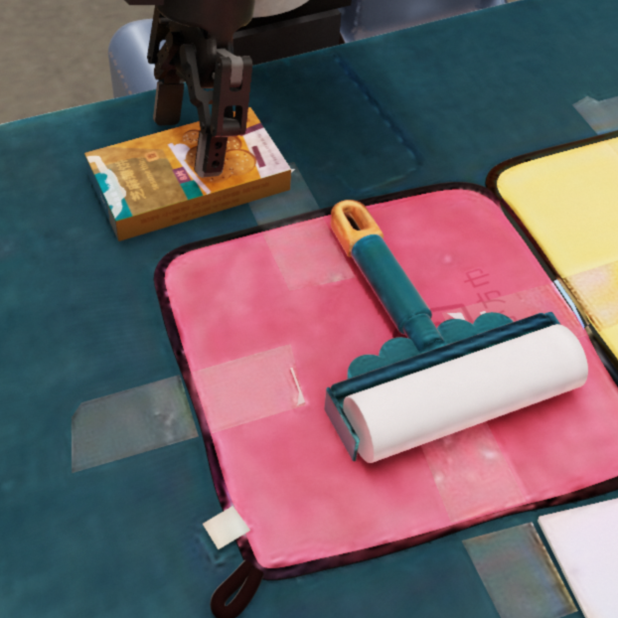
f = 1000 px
(1) What's the spatial distance between the white lint roller @ (456, 368) and the spot at (200, 242)? Answer in inches. Format: JSON
Solution: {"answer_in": 9.3}
(2) Looking at this photo, what's the depth of the spot at (426, 151)? Answer in inches. Format: JSON
Solution: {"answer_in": 33.9}
(3) What's the range from the camera to the white lint roller @ (456, 368)? Answer in inches. Format: JSON
Solution: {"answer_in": 25.9}
(4) Is the spot at (200, 242) or the spot at (154, 461) the nearer one? Format: JSON
Solution: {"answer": "spot at (154, 461)"}
(5) How far apart, point to point, are the spot at (432, 324) and the spot at (105, 420)? Answer in inches. Format: JSON
Solution: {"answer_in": 9.3}
(6) What's farther from the viewpoint: the spot at (105, 420) or the spot at (422, 106)? Format: JSON
Solution: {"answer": "spot at (422, 106)"}
(7) Please estimate how far the spot at (154, 461) lies from the spot at (497, 338). Answer in inches. Format: JSON
Solution: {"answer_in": 9.8}
